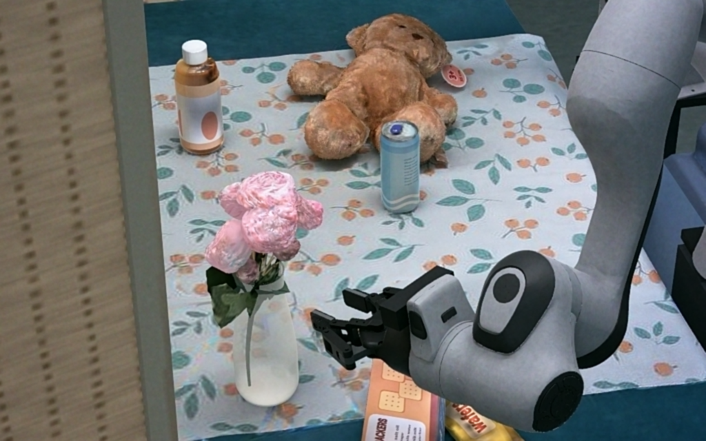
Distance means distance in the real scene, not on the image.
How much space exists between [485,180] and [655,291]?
347 millimetres

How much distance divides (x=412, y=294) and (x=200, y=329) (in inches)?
20.45

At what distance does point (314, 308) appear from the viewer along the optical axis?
2.14 metres

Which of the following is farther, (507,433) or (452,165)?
(452,165)

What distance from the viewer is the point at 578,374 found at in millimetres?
1590

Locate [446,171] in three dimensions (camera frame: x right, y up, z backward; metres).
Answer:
(0.142, 0.074, -2.400)

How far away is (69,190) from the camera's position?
130.9cm

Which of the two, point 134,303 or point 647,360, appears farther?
point 647,360

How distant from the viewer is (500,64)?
265.6 centimetres

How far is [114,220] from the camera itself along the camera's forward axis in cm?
135.1

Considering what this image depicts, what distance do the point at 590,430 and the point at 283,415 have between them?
1.250 ft

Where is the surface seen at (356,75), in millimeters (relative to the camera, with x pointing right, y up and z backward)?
(5, 227, -2461)

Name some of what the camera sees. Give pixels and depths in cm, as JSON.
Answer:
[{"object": "translucent glass container", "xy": [260, 366], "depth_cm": 193.8}, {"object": "blue drink can", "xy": [393, 182], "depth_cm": 228.3}, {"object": "brown teddy bear", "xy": [351, 114], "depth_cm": 239.4}, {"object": "pink flower bouquet", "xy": [268, 196], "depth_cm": 182.5}, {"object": "brown tea bottle", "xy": [206, 111], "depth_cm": 240.2}]

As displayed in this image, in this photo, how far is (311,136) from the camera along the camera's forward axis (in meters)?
2.38

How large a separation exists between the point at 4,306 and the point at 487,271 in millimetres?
988

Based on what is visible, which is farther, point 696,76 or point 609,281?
point 696,76

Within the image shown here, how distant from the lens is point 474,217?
2305 mm

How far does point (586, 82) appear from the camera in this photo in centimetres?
161.4
